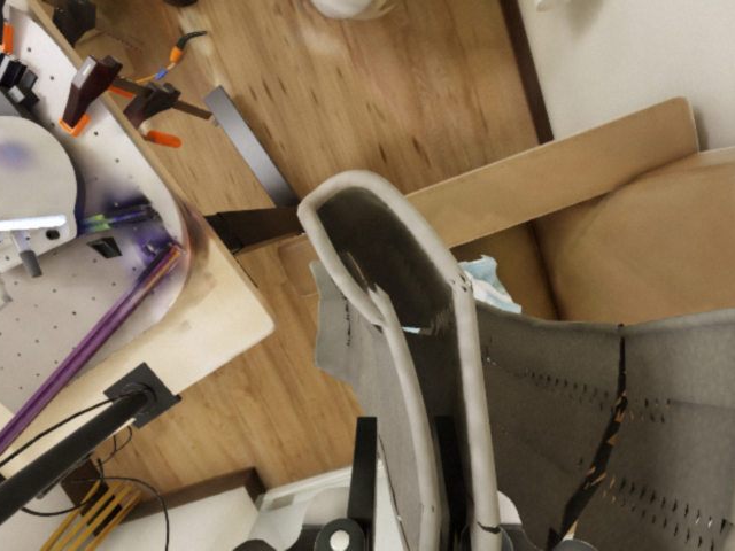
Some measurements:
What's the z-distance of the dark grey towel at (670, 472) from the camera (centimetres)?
The dark grey towel at (670, 472) sits about 10.4 centimetres away.
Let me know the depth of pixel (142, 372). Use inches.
Roughly 22.0 inches.
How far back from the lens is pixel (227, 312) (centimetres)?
Estimated at 52.6 centimetres.
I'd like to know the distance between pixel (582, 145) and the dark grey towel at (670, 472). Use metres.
0.550 metres
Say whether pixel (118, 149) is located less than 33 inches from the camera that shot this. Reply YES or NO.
YES
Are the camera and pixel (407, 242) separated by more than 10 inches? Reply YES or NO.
NO
